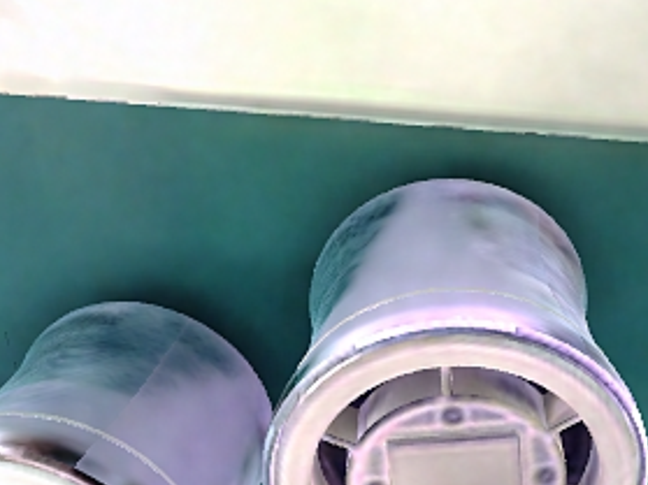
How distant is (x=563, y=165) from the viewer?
0.178m

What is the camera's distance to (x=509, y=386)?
13.7 cm

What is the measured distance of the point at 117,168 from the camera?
189 mm

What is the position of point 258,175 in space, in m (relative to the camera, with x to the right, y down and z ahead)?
(-0.012, -0.013, 0.186)

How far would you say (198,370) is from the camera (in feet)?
0.598

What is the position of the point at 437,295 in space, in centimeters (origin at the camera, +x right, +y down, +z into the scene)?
(1.7, 0.8, 13.6)

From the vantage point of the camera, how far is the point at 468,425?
0.444 feet

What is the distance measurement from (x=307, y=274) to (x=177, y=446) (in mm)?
45

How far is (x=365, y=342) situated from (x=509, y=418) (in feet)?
0.080

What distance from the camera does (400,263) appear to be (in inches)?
6.05

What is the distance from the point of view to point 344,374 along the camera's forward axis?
132 mm

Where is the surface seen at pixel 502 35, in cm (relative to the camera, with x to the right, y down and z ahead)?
(3.2, -3.7, 16.9)

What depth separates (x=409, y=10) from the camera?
0.556 ft

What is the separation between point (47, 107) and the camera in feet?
0.610
